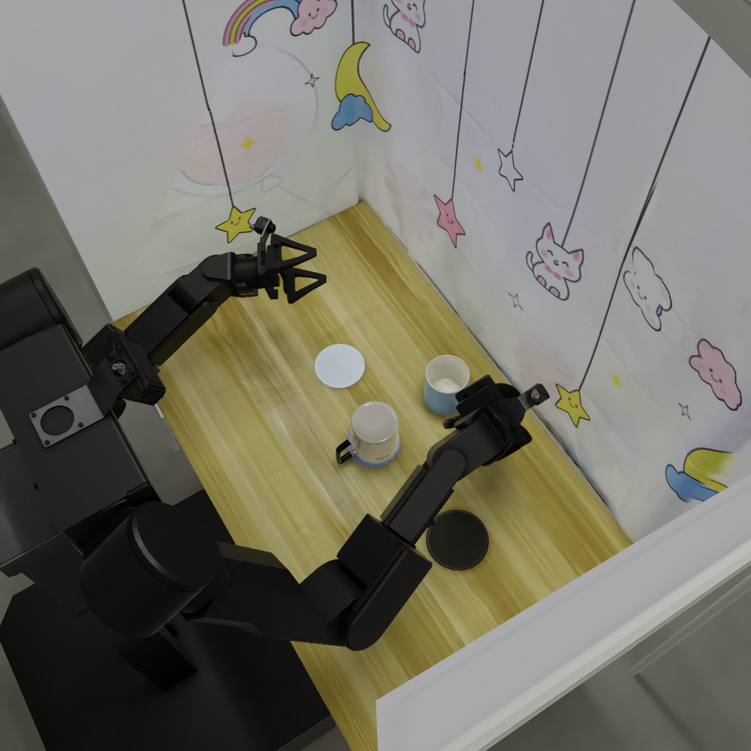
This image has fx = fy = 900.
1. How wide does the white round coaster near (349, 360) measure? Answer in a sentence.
The width across the white round coaster near (349, 360) works out to 10 centimeters.
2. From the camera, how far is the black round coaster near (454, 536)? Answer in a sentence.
From where the picture was taken, the black round coaster near (454, 536) is about 159 centimeters away.
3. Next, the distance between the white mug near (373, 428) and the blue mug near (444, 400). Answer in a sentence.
The direct distance between the white mug near (373, 428) and the blue mug near (444, 400) works out to 15 centimeters.
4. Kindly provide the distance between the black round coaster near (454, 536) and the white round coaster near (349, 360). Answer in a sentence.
The estimated distance from the white round coaster near (349, 360) to the black round coaster near (454, 536) is 40 centimeters.
